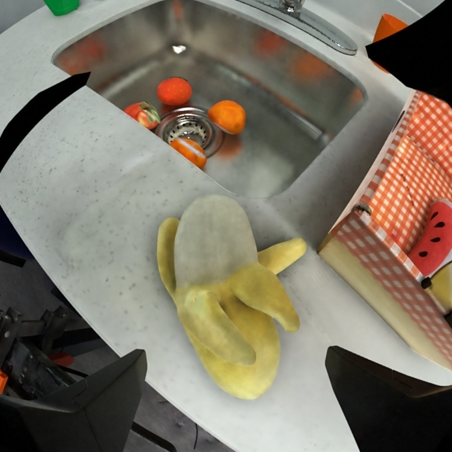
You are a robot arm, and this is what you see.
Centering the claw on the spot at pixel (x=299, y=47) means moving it 113 millimeters right and 308 millimeters up.
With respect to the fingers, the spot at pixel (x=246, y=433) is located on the right.
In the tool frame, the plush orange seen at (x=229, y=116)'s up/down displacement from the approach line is 195 millimeters up.
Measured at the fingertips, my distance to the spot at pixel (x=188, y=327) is 32 millimeters.
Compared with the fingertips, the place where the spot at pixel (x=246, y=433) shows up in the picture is lower.
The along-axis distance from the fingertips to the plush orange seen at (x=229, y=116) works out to 276 millimeters.
